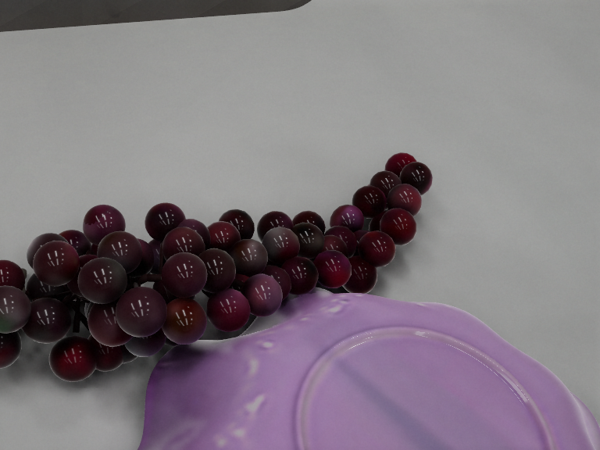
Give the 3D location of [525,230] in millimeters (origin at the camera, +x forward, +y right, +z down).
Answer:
(436, 136, 3)

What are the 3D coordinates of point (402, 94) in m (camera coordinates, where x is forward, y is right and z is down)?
(0.525, 0.075, -0.095)

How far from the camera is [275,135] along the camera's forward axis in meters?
0.47

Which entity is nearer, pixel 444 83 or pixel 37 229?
pixel 37 229

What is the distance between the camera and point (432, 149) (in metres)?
0.48

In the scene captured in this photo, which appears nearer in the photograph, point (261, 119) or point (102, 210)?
point (102, 210)

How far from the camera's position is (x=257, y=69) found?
0.52 meters

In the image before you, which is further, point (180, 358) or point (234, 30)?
point (234, 30)

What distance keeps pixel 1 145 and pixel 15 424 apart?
18.4cm

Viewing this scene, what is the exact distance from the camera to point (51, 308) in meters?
0.29

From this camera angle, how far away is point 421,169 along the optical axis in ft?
1.32

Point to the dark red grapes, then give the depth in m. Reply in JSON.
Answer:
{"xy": [126, 261], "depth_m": 0.289}

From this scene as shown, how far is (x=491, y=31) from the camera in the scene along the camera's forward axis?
0.62 metres

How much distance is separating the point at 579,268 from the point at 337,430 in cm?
23.4

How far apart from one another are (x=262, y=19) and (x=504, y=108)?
200 millimetres

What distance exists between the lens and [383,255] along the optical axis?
36.1 centimetres

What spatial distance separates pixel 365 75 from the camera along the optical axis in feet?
1.76

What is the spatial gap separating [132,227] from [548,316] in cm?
22.8
